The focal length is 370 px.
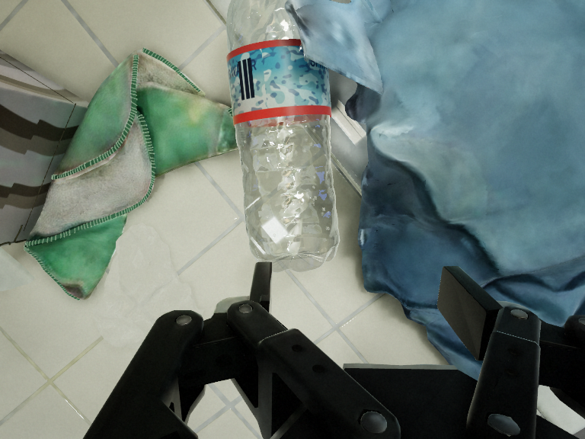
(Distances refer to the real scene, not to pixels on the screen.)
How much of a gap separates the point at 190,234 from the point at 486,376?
238 millimetres

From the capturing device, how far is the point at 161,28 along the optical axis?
0.267m

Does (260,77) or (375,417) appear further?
(260,77)

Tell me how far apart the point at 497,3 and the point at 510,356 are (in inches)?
7.31

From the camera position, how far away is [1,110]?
0.642 ft

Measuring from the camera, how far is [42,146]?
23.8cm

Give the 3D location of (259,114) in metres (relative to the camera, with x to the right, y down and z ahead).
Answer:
(-0.019, -0.059, 0.210)

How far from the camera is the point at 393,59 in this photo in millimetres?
216

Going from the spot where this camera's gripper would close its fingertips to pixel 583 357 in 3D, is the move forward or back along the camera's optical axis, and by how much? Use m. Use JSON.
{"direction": "back", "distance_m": 0.062}

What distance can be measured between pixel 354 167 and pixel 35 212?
233 millimetres

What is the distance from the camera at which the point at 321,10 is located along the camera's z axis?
8.25 inches

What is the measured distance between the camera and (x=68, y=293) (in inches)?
11.39

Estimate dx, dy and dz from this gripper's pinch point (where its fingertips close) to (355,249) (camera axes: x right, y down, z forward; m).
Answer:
(0.020, -0.005, 0.106)

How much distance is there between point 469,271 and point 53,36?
1.086 feet

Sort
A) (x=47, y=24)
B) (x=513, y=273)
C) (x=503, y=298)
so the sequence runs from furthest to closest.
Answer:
(x=47, y=24)
(x=503, y=298)
(x=513, y=273)

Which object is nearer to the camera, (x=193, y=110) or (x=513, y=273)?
(x=513, y=273)

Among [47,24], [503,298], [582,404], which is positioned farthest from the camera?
[47,24]

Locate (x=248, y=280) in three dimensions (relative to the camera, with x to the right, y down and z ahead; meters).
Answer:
(-0.034, 0.047, 0.291)

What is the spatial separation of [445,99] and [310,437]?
146mm

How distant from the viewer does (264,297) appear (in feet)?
0.430

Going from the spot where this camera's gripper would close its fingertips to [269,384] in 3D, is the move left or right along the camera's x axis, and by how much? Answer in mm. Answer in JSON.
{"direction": "left", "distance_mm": 34}

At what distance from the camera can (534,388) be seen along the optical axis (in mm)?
85

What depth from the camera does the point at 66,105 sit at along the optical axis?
238 mm

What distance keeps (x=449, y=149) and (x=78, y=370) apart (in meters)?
0.332

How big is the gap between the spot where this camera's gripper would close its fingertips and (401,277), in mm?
90

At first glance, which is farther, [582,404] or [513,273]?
[513,273]

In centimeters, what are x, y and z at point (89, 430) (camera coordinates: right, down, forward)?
(-4.1, 4.3, 7.6)
